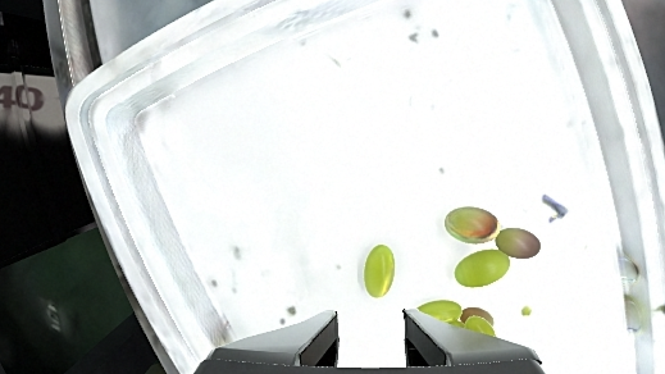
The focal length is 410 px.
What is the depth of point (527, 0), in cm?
20.4
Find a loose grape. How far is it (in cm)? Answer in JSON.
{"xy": [379, 258], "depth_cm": 21.4}
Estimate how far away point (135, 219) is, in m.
0.194
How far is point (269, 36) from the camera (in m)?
0.195
